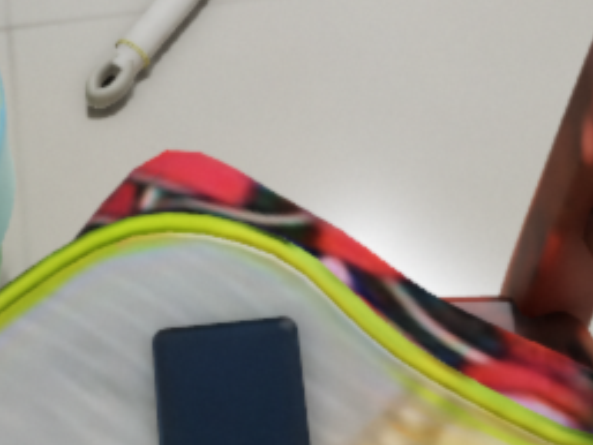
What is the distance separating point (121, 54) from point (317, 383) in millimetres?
662

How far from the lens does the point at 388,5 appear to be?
1.564m

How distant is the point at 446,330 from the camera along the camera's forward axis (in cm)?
93.5

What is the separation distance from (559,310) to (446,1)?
0.640 m

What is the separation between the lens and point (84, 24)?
1559 millimetres

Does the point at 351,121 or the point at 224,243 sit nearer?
the point at 224,243

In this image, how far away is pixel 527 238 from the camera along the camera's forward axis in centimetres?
92.7

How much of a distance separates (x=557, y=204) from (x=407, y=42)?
26.90 inches

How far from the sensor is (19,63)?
154.2 centimetres

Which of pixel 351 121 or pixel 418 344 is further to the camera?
pixel 351 121

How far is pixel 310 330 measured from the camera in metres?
0.921

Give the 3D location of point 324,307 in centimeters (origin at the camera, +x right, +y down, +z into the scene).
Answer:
(1.4, 4.2, 92.8)

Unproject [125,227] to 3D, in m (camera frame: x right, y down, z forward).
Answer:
(-0.087, 0.002, 0.952)

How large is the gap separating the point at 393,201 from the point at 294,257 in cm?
54.5

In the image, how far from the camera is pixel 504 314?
0.966 metres

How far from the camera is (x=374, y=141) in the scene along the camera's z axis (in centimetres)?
150.4
